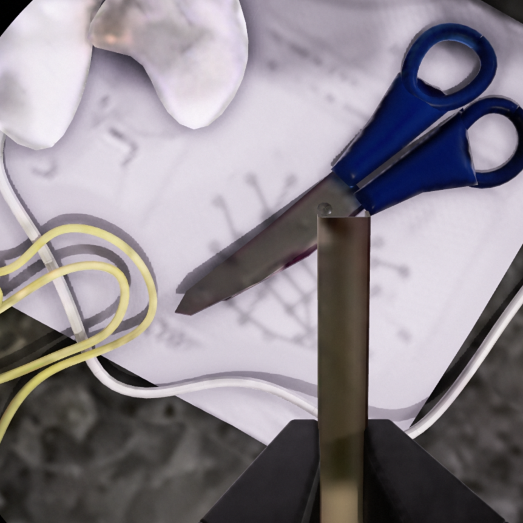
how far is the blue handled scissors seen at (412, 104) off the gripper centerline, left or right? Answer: right 3.0 centimeters
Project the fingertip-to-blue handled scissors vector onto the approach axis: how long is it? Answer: approx. 15.7 centimeters
